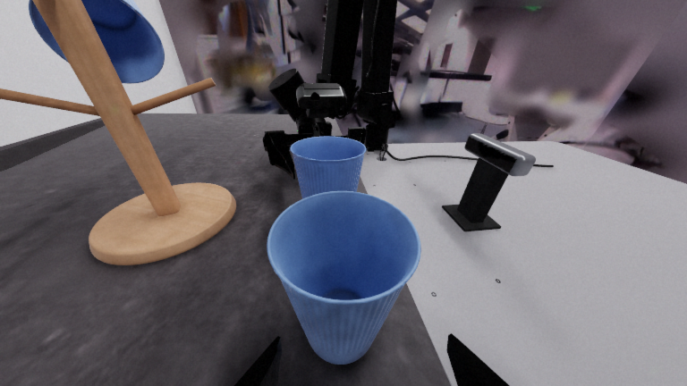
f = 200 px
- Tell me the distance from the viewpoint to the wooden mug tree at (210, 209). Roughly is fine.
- 0.28 meters.
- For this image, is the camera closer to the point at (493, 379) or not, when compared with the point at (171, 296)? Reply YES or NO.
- YES.
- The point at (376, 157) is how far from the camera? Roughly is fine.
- 0.51 meters.
